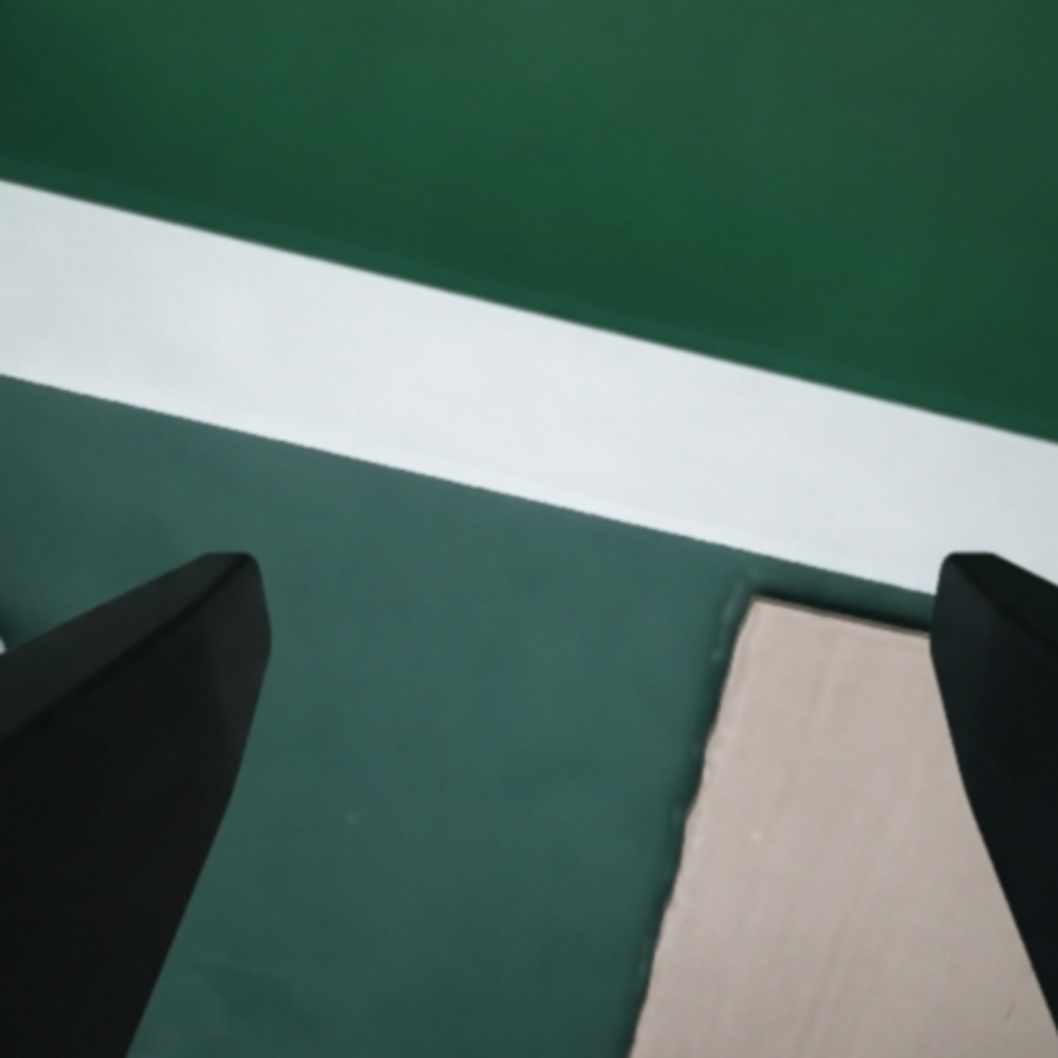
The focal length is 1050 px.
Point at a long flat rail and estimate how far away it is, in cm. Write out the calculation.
Pixel: (549, 382)
Endpoints: (589, 513), (633, 335)
Span in the image = sqrt((633 - 589)**2 + (513 - 335)**2) = 183 px
Physical span ~ 4.0 cm
Distance from the camera = focal length * physical span / span in the image = 1050 * 4.0 / 183 = 23.0 cm
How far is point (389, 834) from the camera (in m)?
0.264
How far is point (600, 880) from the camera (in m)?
0.269
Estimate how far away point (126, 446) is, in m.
0.229
